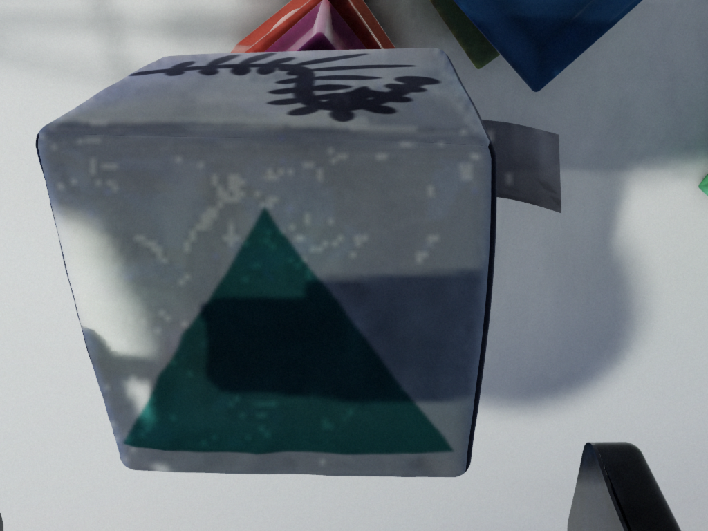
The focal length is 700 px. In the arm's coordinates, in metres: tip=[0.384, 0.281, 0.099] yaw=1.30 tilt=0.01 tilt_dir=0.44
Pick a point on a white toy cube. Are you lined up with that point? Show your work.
White toy cube: pixel (199, 281)
Going straight down, the gripper lands at: (296, 351)
Error right in the picture ≈ -0.017 m
Error up in the picture ≈ 0.015 m
Picture right, in the arm's axes = (cos(yaw), sin(yaw)) = (cos(1.30), sin(1.30)) = (0.267, 0.964)
Picture up, in the arm's axes = (-sin(yaw), cos(yaw)) = (-0.964, 0.267)
Move = error right × picture right + error up × picture up = -0.017 × (0.267, 0.964) + 0.015 × (-0.964, 0.267) = (-0.019, -0.012) m
New position = tip + move = (0.384, 0.281) + (-0.019, -0.012) = (0.365, 0.269) m
Distance to move = √((-0.019)² + (-0.012)²) = 0.022 m
Lined up (within 0.02 m)? 0.022 ≥ 0.02, so no
